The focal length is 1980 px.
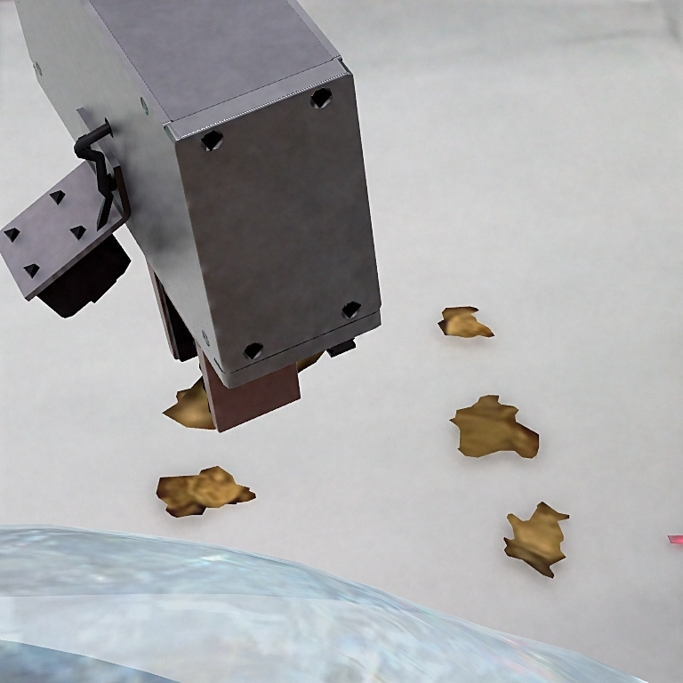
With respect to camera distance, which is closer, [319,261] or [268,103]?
[268,103]

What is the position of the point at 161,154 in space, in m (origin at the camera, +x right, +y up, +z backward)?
(-0.041, 0.042, -0.448)

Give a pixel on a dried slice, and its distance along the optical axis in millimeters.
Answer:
[474,425], 1089 millimeters

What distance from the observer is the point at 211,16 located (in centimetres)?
45.8

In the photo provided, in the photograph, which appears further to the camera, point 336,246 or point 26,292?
point 26,292

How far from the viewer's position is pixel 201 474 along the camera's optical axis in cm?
107.0

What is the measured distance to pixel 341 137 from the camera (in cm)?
45.0

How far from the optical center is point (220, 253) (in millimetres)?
457

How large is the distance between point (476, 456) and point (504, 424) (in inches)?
1.21

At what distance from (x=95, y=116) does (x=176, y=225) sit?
0.196 feet

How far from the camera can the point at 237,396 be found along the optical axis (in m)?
0.571

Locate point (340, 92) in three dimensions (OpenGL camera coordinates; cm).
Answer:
(0.0, 5.6, -44.1)

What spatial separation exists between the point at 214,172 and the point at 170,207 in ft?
0.088

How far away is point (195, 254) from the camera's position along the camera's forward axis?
45.8 cm

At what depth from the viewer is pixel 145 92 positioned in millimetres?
441

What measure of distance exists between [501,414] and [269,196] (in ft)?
2.155

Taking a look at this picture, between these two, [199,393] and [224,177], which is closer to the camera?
[224,177]

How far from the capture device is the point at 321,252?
47.2 cm
